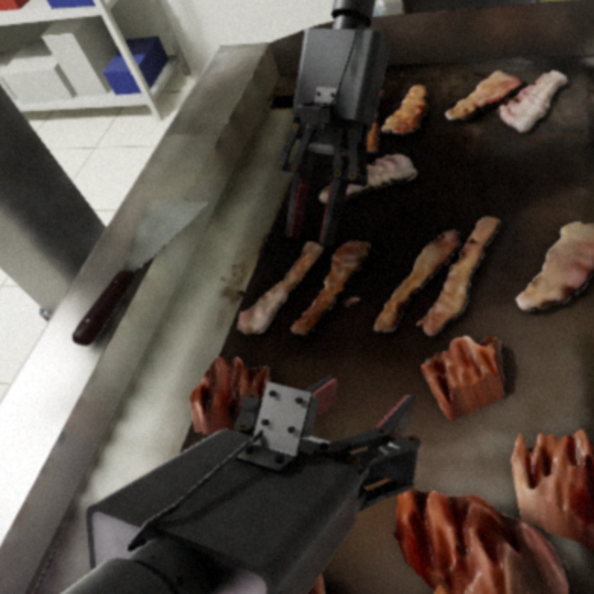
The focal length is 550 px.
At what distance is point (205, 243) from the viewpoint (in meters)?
0.779

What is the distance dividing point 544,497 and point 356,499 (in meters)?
0.234

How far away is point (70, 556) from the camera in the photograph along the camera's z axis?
0.534 metres

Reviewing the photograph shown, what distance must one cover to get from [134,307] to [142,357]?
0.199 feet

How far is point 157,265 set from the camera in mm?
703

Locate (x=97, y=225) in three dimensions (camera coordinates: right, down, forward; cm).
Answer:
(-34.8, -11.9, 104.8)

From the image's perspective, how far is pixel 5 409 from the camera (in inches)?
23.74

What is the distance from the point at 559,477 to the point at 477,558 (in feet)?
0.323

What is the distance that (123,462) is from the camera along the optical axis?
0.588 metres

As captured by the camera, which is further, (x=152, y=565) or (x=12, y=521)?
(x=12, y=521)

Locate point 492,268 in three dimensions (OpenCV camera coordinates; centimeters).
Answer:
(22.2, -3.1, 61.3)

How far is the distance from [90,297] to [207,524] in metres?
0.504

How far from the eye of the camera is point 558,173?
68.1 centimetres

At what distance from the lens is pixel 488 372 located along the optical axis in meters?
0.511

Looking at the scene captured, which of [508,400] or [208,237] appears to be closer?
[508,400]

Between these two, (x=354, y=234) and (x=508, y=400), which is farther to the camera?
(x=354, y=234)

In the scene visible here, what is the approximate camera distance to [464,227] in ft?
2.180
